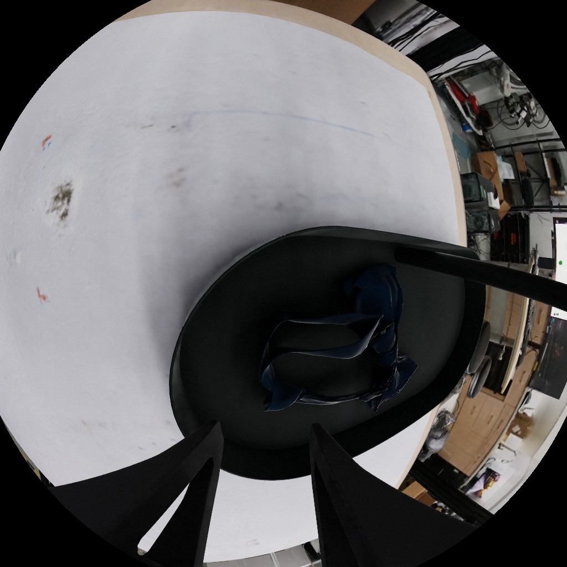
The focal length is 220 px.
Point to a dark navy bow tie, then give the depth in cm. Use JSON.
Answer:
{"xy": [361, 292], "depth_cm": 11.6}

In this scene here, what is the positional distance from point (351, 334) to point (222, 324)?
8.0 cm

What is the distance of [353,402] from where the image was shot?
0.143 m

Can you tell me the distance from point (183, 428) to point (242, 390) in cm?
4.2

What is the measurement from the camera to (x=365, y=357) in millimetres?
139

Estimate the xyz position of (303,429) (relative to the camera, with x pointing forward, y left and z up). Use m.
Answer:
(0.130, -0.014, -0.105)

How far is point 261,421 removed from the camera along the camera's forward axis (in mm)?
117

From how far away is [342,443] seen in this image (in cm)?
13.1

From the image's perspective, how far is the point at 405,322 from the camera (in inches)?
5.92

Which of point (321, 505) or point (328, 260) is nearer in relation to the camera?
point (321, 505)

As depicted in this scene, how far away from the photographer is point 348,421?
0.145 m

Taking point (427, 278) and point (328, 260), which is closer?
point (328, 260)

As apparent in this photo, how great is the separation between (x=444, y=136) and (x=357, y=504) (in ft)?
1.214

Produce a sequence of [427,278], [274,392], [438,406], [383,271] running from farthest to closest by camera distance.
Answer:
[438,406] > [427,278] > [383,271] > [274,392]

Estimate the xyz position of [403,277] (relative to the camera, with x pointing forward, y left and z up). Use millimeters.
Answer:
(143, -89, 5)

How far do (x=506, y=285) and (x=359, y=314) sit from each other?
82mm

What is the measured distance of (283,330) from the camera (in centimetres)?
11.4

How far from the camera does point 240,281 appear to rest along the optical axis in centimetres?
10.3
